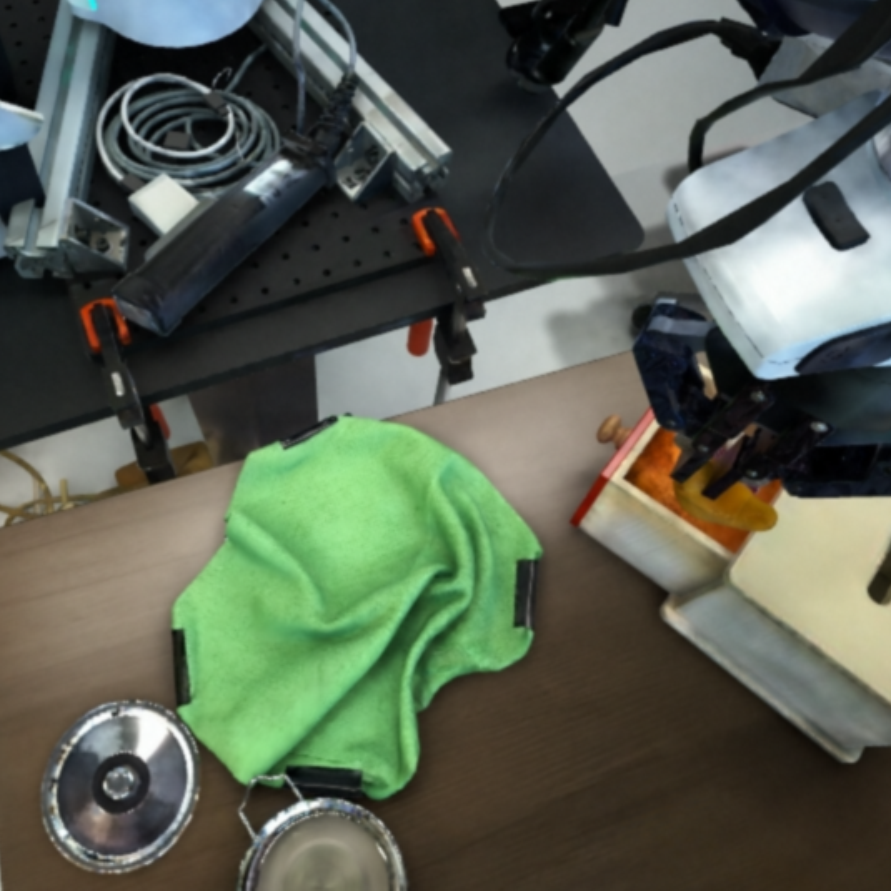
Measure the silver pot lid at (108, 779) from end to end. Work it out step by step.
Real size ~ 9.7 cm
Opposite edges: (53, 752), (189, 820)
Apparent size = sqrt((189 - 53)**2 + (820 - 752)**2) = 152 px
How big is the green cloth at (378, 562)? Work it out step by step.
Real size ~ 26.4 cm
Opposite edges: (208, 748), (471, 463)
Apparent size = sqrt((471 - 208)**2 + (748 - 463)**2) = 388 px
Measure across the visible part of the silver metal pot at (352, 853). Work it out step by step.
Real size ~ 8.4 cm
Opposite edges: (248, 832), (389, 832)
Apparent size = 389 - 248 = 141 px
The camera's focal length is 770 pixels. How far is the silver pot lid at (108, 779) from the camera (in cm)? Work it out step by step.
Depth = focal length * real size / apparent size = 770 * 9.7 / 152 = 49.1 cm
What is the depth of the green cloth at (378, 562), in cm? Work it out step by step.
Depth = focal length * real size / apparent size = 770 * 26.4 / 388 = 52.4 cm
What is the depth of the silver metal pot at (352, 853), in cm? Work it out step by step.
Depth = focal length * real size / apparent size = 770 * 8.4 / 141 = 45.9 cm
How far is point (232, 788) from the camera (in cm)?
48.8
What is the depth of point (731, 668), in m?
0.52
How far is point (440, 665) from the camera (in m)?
0.51
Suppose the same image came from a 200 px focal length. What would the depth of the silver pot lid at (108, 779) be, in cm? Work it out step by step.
Depth = focal length * real size / apparent size = 200 * 9.7 / 152 = 12.8 cm
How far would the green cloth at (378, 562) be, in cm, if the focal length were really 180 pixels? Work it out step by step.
Depth = focal length * real size / apparent size = 180 * 26.4 / 388 = 12.2 cm
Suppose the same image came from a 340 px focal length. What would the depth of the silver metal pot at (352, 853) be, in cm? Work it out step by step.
Depth = focal length * real size / apparent size = 340 * 8.4 / 141 = 20.3 cm
